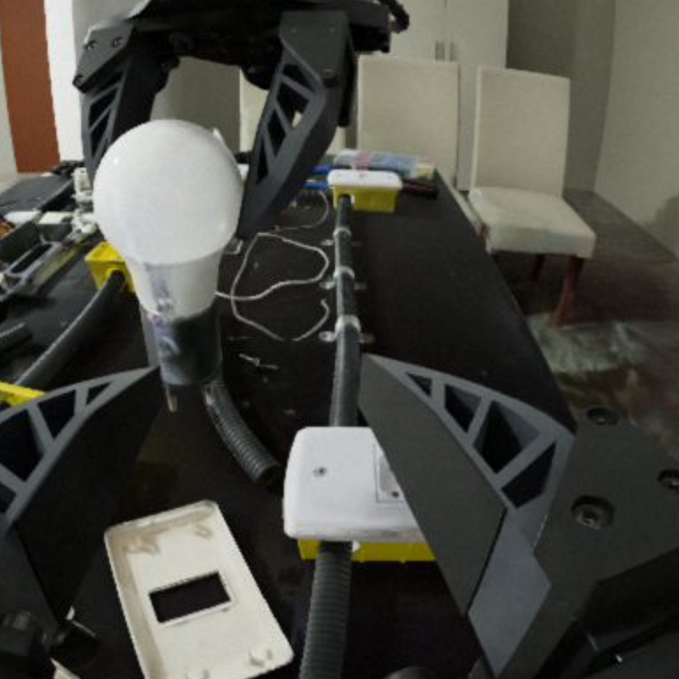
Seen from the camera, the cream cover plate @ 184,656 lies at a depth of 20.6 cm.
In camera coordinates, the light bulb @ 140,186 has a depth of 14.1 cm.
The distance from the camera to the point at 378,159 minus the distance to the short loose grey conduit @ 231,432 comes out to 61.0 cm.
